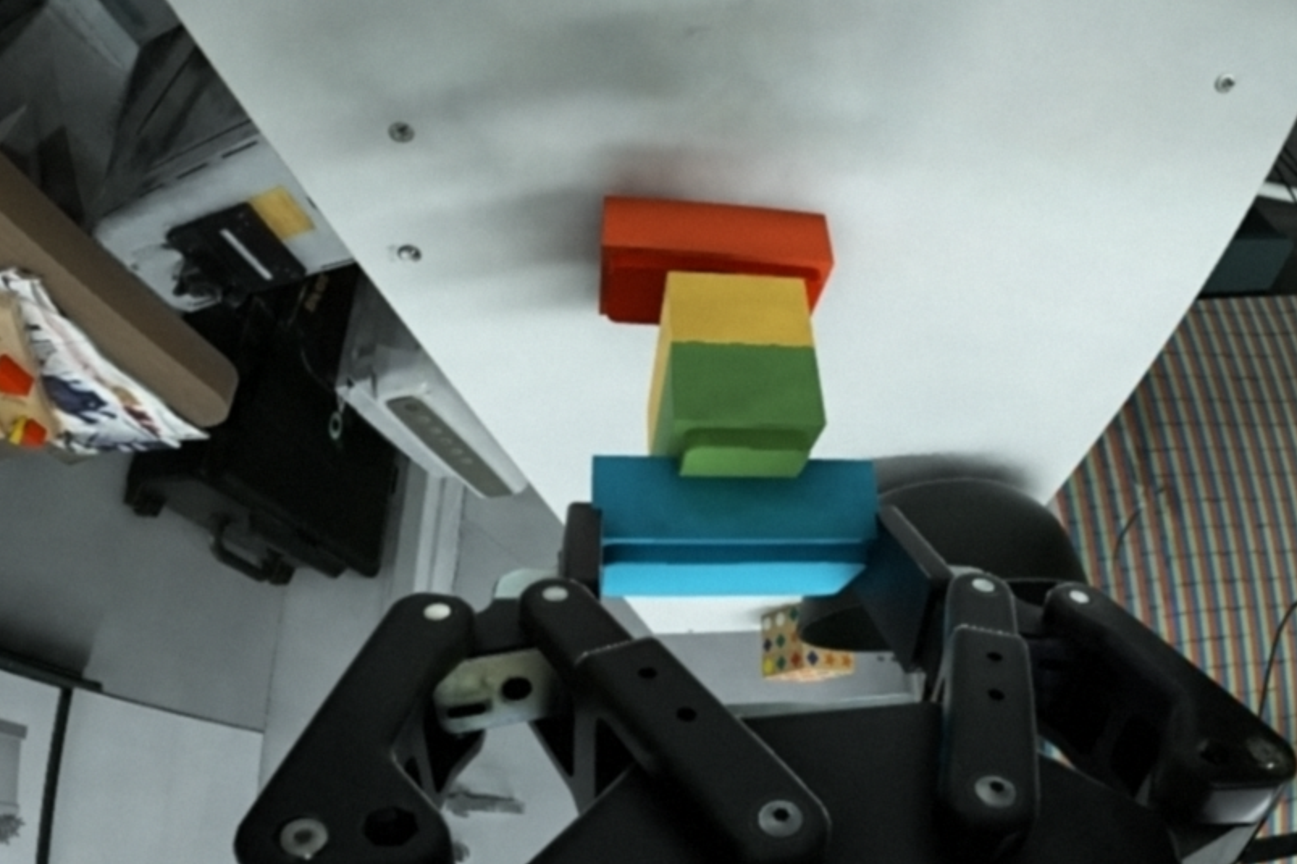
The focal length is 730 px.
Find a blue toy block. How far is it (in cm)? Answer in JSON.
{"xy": [780, 538], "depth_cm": 15.1}
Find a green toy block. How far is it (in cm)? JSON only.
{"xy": [774, 422], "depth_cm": 14.4}
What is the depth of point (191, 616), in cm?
114.0
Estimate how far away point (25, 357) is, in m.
0.375
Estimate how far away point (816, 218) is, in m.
0.195
